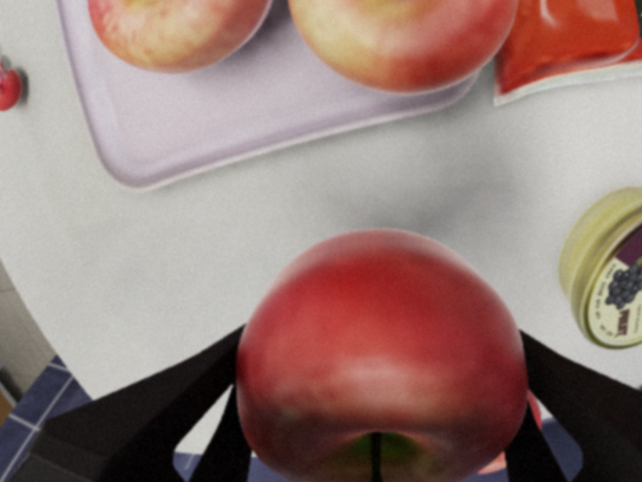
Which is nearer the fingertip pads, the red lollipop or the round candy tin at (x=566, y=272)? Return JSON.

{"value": "round candy tin"}

